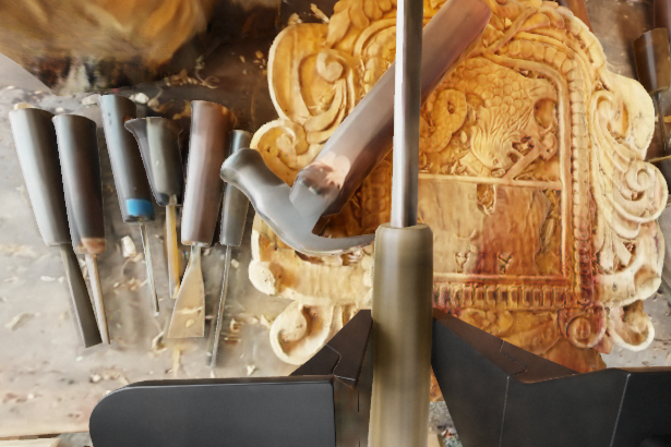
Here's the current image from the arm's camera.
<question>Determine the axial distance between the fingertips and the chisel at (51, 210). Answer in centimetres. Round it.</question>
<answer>15 cm</answer>
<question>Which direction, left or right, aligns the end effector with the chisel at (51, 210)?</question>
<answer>left</answer>
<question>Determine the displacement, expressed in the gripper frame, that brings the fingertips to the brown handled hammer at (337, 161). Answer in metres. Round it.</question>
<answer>left: 0.03 m; up: 0.06 m; forward: 0.12 m</answer>
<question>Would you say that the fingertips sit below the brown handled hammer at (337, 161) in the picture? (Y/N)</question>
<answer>Y</answer>
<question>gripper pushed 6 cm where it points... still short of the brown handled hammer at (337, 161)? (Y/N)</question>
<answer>Y</answer>
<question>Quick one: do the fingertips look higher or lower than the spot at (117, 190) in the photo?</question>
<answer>lower</answer>
